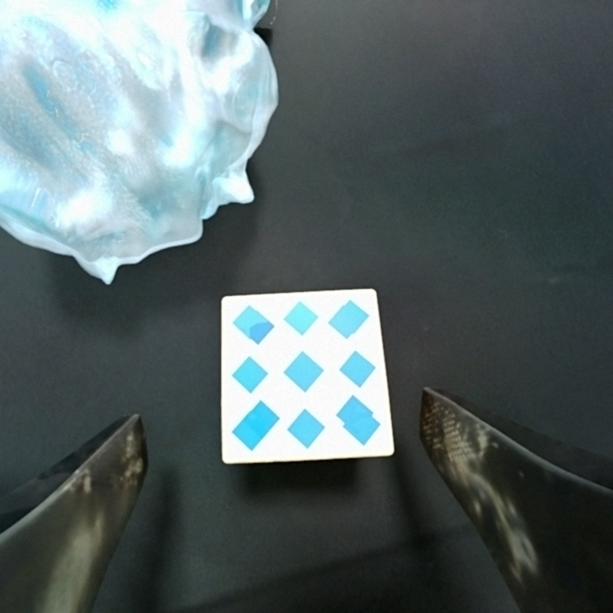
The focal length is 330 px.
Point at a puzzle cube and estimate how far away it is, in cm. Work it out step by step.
Pixel: (306, 410)
Endpoints: (299, 293), (308, 459)
Apparent span = √((308 - 299)² + (459 - 293)²) = 166 px
Real span ≈ 5.5 cm
Distance = focal length × real span / apparent span = 330 × 5.5 / 166 = 10.9 cm
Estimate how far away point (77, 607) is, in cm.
7.4
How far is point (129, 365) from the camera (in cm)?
16.7
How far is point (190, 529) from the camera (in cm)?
15.0
